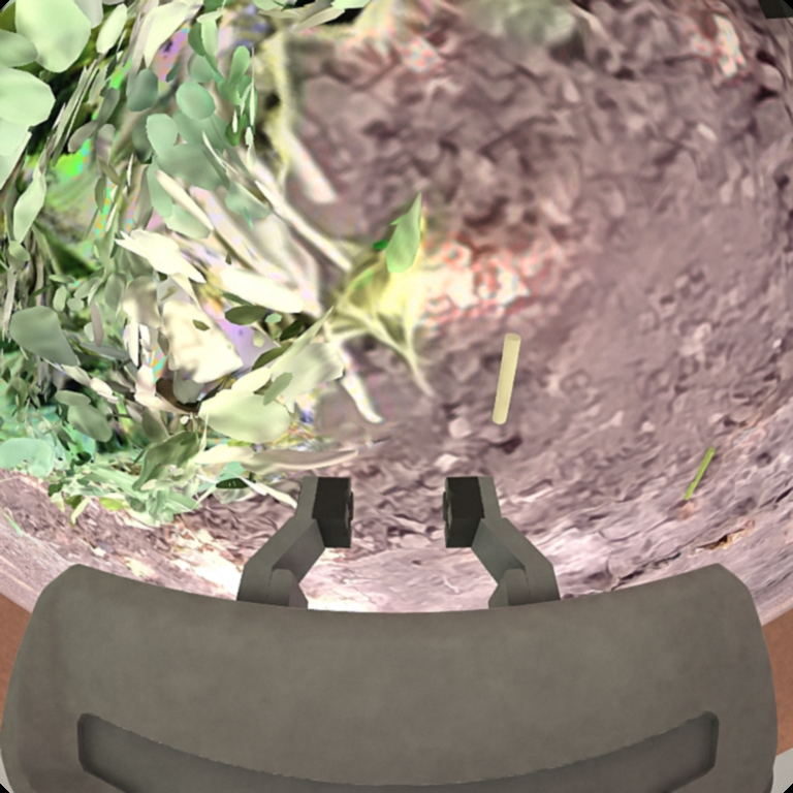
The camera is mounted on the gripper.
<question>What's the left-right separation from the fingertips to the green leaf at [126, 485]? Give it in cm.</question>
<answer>17.8 centimetres to the left</answer>
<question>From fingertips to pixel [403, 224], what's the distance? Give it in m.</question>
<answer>0.118 metres</answer>
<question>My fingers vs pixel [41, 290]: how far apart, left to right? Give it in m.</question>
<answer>0.174 metres to the left</answer>
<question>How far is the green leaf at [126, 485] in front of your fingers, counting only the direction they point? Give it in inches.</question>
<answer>1.7 inches</answer>
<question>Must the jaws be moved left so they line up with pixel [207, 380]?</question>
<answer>Yep</answer>
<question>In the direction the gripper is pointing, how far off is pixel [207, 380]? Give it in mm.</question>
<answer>58 millimetres</answer>
